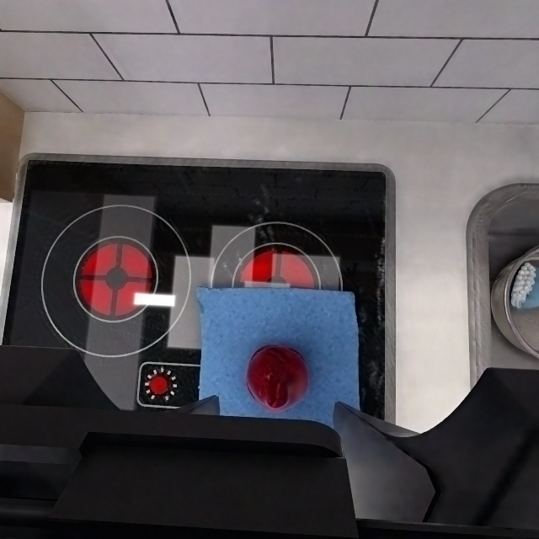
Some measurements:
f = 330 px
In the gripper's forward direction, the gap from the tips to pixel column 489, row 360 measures 63 mm.
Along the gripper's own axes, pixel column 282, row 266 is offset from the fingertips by 1 mm right, 23 mm up and 98 mm forward.
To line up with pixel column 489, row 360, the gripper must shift right.
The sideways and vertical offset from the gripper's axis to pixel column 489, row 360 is 139 mm right and 25 mm down.
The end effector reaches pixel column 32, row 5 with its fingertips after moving 126 mm left, 169 mm up and 94 mm forward.
